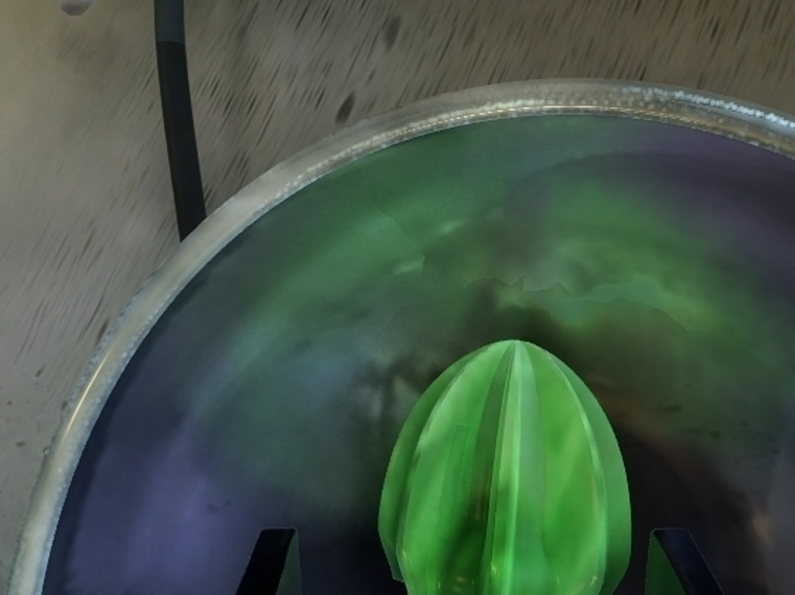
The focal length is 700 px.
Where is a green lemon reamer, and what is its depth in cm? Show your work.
Location: (491, 426)
Edges: (384, 482), (627, 486)
Size in the image = sqrt((627 - 384)^2 + (486 - 482)^2) = 243 px
Real size ≈ 5.5 cm
Depth = focal length * real size / size in the image = 700 * 5.5 / 243 = 15.8 cm
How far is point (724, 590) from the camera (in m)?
0.172
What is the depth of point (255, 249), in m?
0.148
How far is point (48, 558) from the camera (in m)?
0.133
